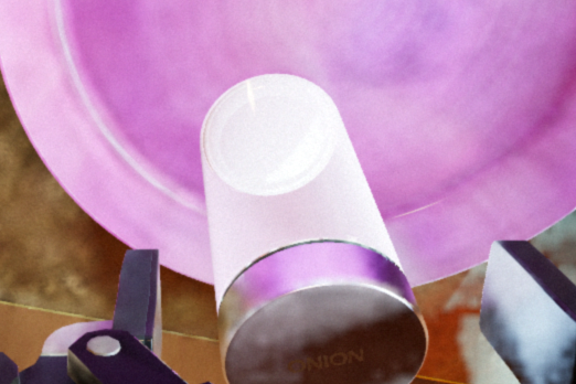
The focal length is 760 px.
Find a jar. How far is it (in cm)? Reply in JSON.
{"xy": [258, 206], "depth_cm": 17.2}
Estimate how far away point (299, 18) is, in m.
0.21
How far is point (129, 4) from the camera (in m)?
0.21
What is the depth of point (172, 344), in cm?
28.3
